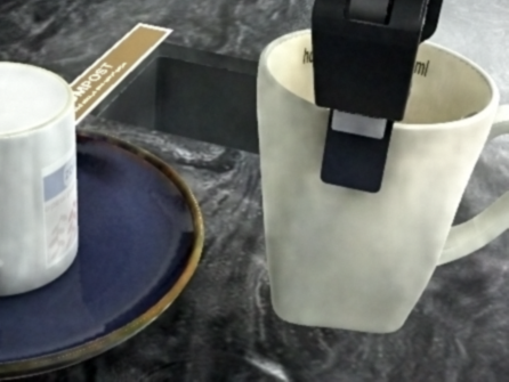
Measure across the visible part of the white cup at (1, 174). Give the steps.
Physical span ≈ 12.2 cm
Endpoints: (1, 61), (1, 296)
Span in pixels = 296 - 61 = 235 px
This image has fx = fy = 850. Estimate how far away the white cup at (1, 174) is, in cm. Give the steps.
Distance = focal length * physical span / span in pixels = 850 * 12.2 / 235 = 44.1 cm
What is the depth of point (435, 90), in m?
0.368
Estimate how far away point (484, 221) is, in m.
0.360
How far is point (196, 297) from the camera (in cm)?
46.2
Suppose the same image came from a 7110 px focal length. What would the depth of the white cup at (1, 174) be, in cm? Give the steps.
Distance = focal length * physical span / span in pixels = 7110 * 12.2 / 235 = 369.1 cm
